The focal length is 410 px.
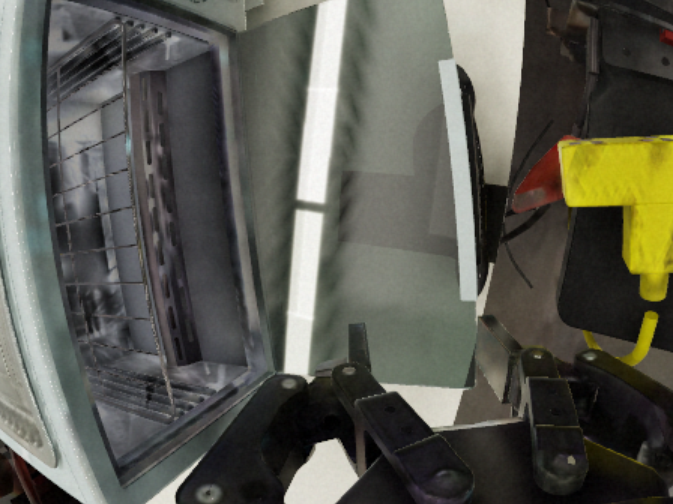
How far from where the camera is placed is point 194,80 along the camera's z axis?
27.6 cm

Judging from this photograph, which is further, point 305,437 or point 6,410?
point 6,410

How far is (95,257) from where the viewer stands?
323 mm

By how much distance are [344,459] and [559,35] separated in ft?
1.266

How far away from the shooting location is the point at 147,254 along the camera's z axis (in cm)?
29.7

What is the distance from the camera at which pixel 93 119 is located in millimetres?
320

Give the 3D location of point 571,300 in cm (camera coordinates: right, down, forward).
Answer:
(15.0, 2.9, 22.9)

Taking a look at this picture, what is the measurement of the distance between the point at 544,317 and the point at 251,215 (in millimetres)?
906

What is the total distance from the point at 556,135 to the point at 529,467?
97.8cm

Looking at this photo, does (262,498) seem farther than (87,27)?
No

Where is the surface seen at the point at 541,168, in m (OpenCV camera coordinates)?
(0.115, -0.048, 0.208)

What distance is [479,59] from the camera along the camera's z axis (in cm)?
23.2

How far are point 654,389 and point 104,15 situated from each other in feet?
0.966

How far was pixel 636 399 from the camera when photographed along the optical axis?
0.089 m

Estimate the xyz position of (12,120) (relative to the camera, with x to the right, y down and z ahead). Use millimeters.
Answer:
(-125, -53, 118)

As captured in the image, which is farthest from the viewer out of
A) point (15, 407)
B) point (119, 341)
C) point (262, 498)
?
point (119, 341)

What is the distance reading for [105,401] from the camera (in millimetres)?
240

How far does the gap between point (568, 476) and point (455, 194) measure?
164mm

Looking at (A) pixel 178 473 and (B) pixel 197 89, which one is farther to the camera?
(B) pixel 197 89

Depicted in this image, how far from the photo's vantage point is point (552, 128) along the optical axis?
0.860m

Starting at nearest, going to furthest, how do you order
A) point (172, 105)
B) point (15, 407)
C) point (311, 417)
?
point (311, 417), point (15, 407), point (172, 105)

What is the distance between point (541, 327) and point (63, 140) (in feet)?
3.415

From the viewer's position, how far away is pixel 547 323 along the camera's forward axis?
36.76 inches
